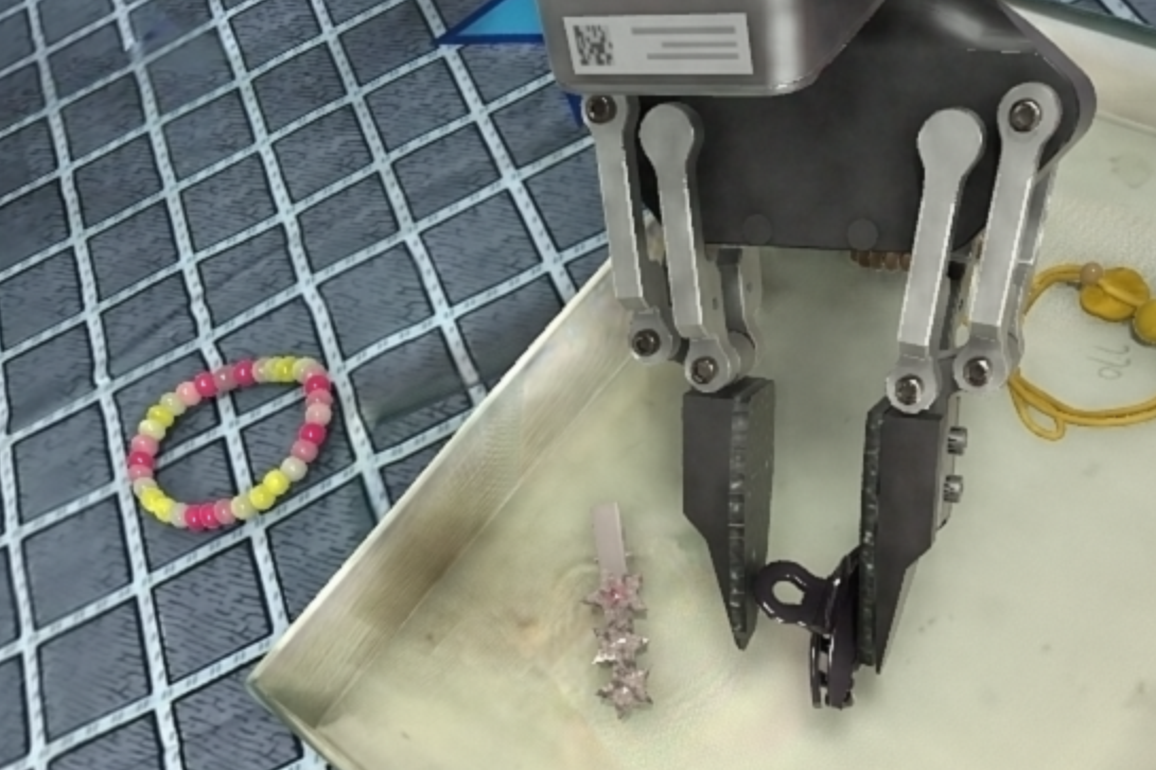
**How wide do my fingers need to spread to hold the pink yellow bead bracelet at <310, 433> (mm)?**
69 mm

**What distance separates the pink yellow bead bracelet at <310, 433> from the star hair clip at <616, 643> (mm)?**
129 mm

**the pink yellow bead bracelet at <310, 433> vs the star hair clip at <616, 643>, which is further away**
The pink yellow bead bracelet

